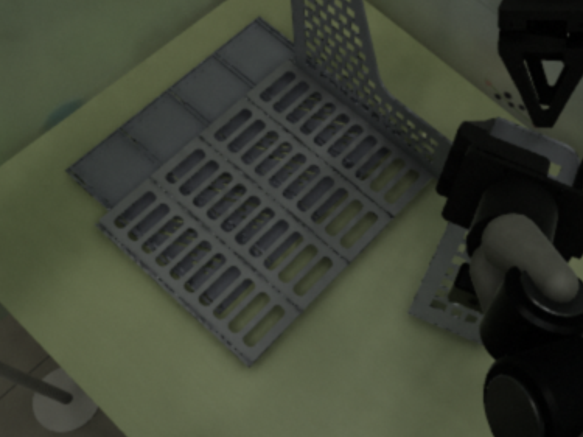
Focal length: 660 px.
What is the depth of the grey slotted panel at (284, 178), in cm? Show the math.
Real span: about 31.8 cm
Edges: (171, 296), (351, 110)
Apparent span = sqrt((351 - 171)^2 + (296 - 110)^2) = 259 px
Distance = focal length * real span / apparent span = 660 * 31.8 / 259 = 81.0 cm
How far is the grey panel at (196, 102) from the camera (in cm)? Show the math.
Real span: about 32.2 cm
Edges: (86, 191), (282, 35)
Apparent span = sqrt((282 - 86)^2 + (191 - 35)^2) = 251 px
Distance = focal length * real span / apparent span = 660 * 32.2 / 251 = 84.7 cm
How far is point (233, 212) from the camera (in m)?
0.770
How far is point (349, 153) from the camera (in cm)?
80.5
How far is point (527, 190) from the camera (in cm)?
45.0
